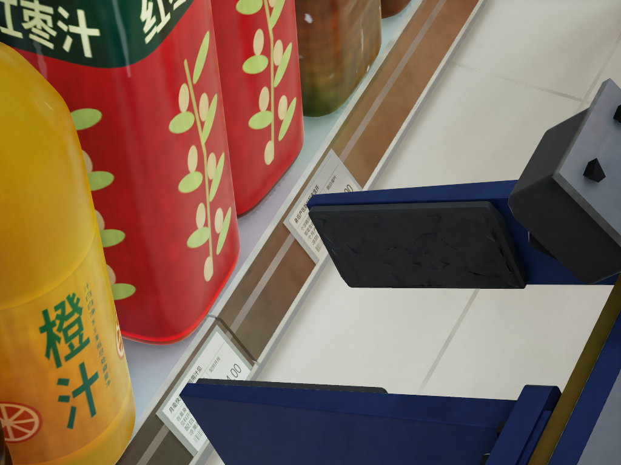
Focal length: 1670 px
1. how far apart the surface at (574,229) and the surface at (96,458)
52.5 cm
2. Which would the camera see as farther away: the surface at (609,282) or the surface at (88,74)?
the surface at (88,74)
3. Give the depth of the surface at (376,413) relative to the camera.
33.0 cm
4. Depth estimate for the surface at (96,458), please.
79.5 cm
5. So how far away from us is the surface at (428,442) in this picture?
32.7 cm
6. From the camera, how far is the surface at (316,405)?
34.1 cm
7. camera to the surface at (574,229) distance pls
30.3 cm
